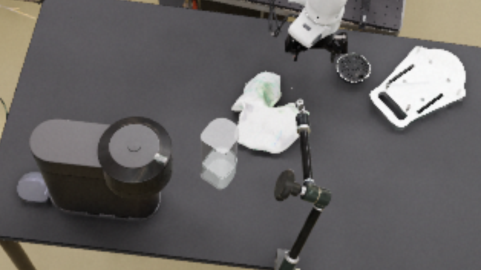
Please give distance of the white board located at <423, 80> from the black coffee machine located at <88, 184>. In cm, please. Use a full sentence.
distance from the white board located at <423, 80> to the black coffee machine located at <88, 184> is roughly 92 cm
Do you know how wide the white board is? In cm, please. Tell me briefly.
The white board is roughly 16 cm across.
